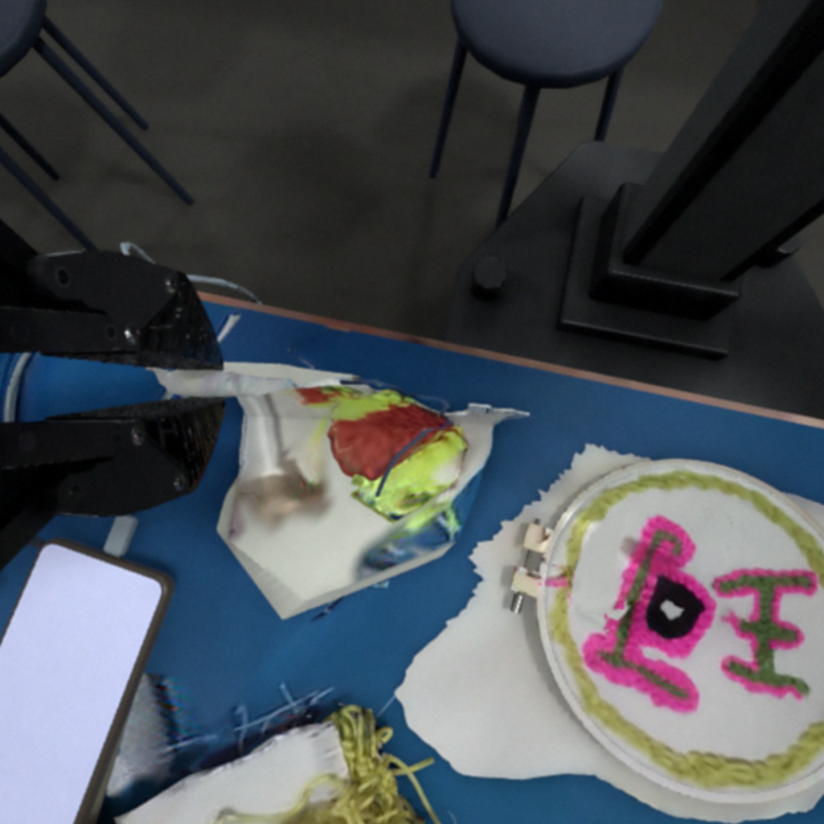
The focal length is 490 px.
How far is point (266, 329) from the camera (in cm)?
30.5
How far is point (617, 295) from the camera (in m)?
0.702
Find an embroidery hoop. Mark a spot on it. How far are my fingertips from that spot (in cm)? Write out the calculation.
Where the fingertips would meet: pixel (212, 383), depth: about 19.6 cm
Embroidery hoop: pixel (679, 619), depth: about 24.1 cm
Ahead = object depth - fingertip depth = 24.1 - 19.6 = 4.5 cm
Right of the fingertips: about 21.1 cm
Down from the fingertips: about 11.3 cm
Straight-line distance = sqrt(ahead^2 + right^2 + down^2) = sqrt(4.5^2 + 21.1^2 + 11.3^2) = 24.4 cm
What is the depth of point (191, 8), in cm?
127.1
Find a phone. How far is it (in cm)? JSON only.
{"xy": [27, 702], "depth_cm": 23.7}
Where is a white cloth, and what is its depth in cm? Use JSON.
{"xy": [275, 786], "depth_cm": 22.9}
